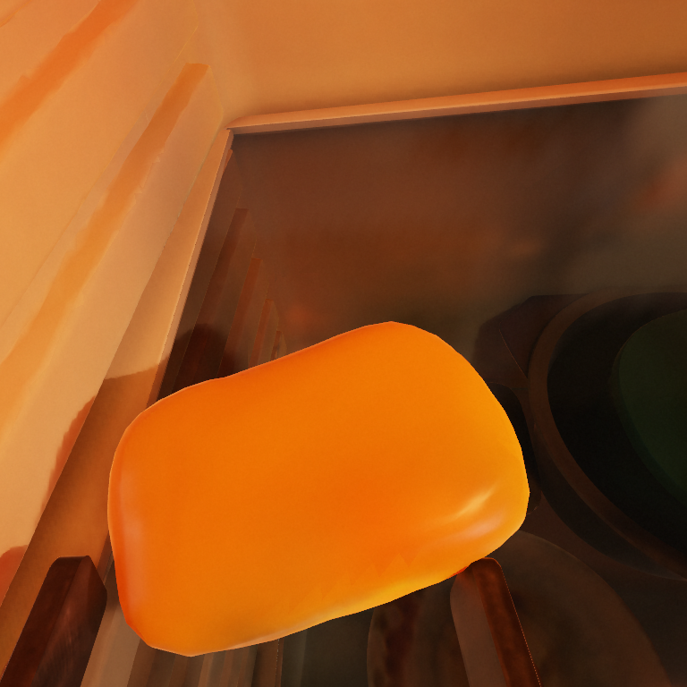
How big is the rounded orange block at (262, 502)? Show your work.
True size ≈ 9.4 cm
Endpoints: (113, 554), (507, 418)
Size in pixels = √((507 - 113)² + (554 - 418)²) = 417 px
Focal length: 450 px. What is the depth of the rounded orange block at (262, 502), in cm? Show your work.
Depth = focal length × true size / size in pixels = 450 × 9.4 / 417 = 10.1 cm
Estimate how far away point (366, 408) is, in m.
0.105
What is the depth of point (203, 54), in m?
0.242
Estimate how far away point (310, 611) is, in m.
0.089
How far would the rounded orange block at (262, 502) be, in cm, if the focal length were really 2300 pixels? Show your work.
Depth = focal length × true size / size in pixels = 2300 × 9.4 / 417 = 51.8 cm
